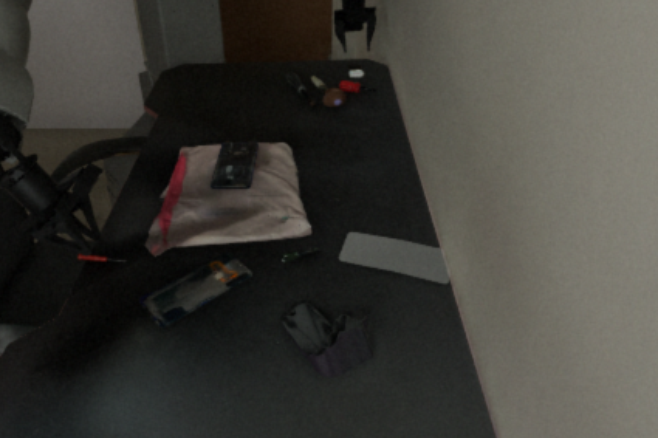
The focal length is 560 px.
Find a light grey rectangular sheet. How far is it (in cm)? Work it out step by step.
Pixel: (372, 245)
Edge pixels: (344, 244), (448, 267)
Apparent span = sqrt((448 - 344)**2 + (267 - 244)**2) = 107 px
Actual span ~ 15.8 cm
Distance = focal length * actual span / apparent span = 560 * 15.8 / 107 = 82.7 cm
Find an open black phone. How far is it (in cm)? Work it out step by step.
Pixel: (226, 167)
Edge pixels: (215, 165), (255, 165)
Apparent span = 255 - 215 = 40 px
Actual span ~ 7.7 cm
Distance = focal length * actual span / apparent span = 560 * 7.7 / 40 = 107.8 cm
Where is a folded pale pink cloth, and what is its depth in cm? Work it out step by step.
Pixel: (188, 192)
Edge pixels: (164, 201), (298, 185)
Apparent span = sqrt((298 - 164)**2 + (201 - 185)**2) = 135 px
Actual span ~ 24.2 cm
Distance = focal length * actual span / apparent span = 560 * 24.2 / 135 = 100.4 cm
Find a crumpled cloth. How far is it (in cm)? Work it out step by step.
Pixel: (339, 352)
Edge pixels: (294, 343), (366, 334)
Apparent span = sqrt((366 - 294)**2 + (343 - 334)**2) = 73 px
Actual span ~ 9.2 cm
Distance = focal length * actual span / apparent span = 560 * 9.2 / 73 = 70.6 cm
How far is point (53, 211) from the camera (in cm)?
79.5
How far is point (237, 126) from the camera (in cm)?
122.0
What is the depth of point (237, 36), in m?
2.601
